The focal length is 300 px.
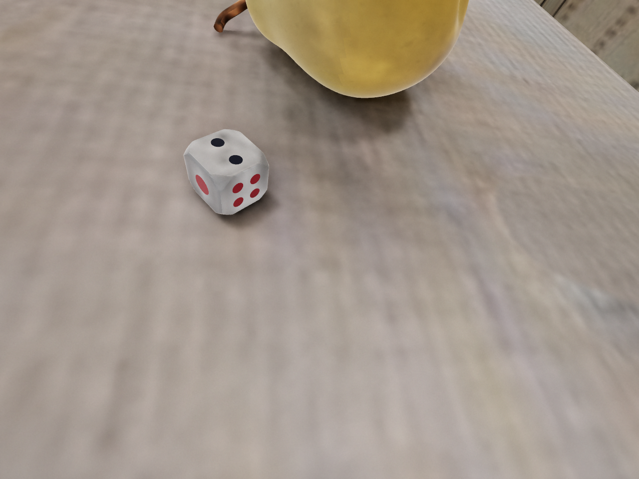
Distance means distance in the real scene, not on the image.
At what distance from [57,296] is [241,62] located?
0.111 metres

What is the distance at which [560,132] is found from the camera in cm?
15.1

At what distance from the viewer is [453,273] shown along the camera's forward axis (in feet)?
0.297

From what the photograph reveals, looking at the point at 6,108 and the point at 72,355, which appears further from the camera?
the point at 6,108

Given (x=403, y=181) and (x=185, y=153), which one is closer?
(x=185, y=153)

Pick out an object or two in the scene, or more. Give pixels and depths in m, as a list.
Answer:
- small white die [234, 186]: 0.076 m

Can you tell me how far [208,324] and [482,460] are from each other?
0.067 meters

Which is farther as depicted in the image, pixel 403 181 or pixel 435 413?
pixel 403 181

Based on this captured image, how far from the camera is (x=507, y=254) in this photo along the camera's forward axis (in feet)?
0.326

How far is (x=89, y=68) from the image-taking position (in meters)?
0.107

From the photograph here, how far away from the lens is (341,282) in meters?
0.081

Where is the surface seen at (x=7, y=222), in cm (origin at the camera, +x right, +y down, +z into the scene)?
(-7.5, -0.4, 7.2)

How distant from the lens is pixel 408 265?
89 mm

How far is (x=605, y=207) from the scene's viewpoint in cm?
12.5

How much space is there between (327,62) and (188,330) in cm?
9.4

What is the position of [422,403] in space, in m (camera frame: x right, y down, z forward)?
(0.023, 0.038, 0.069)

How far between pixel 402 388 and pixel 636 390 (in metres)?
0.068

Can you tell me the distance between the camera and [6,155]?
0.082 m
